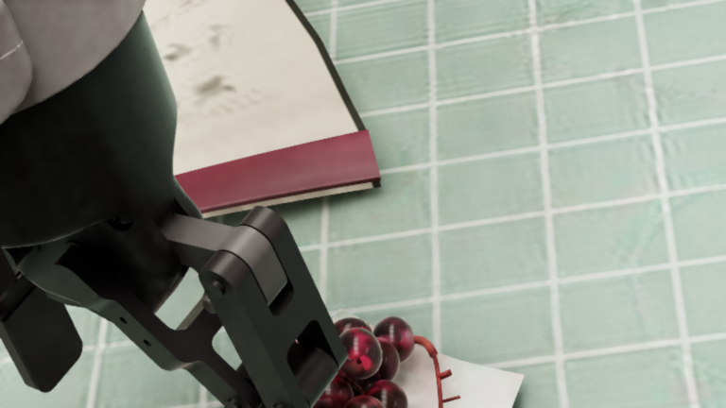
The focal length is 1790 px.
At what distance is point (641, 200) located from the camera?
72.9 centimetres

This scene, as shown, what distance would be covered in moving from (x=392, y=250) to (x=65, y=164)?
0.318 metres

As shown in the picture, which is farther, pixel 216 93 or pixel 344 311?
pixel 216 93

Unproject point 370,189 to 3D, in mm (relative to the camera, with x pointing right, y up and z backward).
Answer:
(3, 6, -770)

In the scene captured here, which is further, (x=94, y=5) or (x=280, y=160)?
(x=280, y=160)

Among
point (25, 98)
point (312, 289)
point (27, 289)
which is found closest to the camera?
point (25, 98)

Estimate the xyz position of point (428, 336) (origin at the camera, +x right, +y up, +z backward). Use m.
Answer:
(0.026, -0.052, -0.705)

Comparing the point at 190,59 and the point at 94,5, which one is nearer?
the point at 94,5

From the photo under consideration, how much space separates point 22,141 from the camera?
0.428 meters

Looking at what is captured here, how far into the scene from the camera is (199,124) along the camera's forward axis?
805 millimetres

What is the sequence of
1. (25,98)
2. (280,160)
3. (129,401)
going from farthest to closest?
1. (280,160)
2. (129,401)
3. (25,98)

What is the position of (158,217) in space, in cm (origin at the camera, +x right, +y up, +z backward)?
(-5.3, -0.4, -46.5)

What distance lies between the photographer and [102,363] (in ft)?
2.417

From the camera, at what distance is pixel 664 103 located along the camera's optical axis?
765 millimetres

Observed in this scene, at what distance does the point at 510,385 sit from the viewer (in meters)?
0.669

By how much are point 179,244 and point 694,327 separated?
0.277 m

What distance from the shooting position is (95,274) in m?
0.478

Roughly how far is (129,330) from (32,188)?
0.212 ft

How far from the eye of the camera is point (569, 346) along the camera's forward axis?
685 millimetres

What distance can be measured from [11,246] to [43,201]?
0.059 ft

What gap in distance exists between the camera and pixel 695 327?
0.677m

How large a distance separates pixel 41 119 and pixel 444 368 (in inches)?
11.45

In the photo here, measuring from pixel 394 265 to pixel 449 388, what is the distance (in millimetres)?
77
